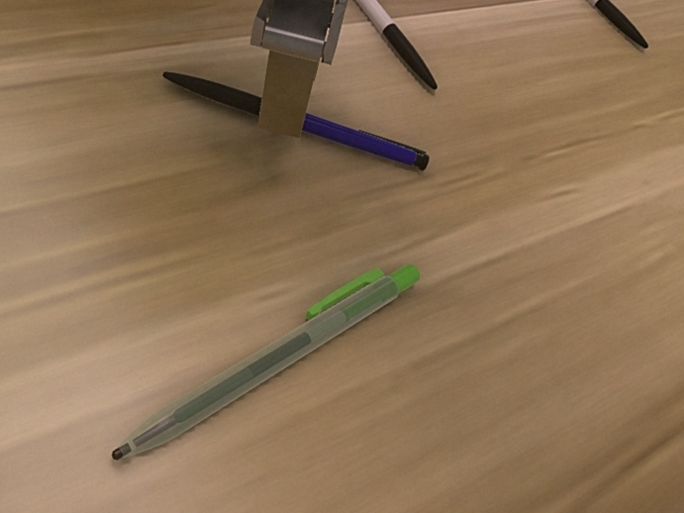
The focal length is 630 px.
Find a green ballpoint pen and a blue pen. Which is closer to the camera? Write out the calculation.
Green ballpoint pen: pixel (316, 333), depth ~ 25.0 cm
Blue pen: pixel (335, 130), depth ~ 32.3 cm
Comparison: 25.0 < 32.3
Closer to the camera: green ballpoint pen
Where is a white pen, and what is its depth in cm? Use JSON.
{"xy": [418, 64], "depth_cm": 37.4}
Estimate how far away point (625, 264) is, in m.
0.331
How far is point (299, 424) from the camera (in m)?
0.237
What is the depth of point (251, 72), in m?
0.345
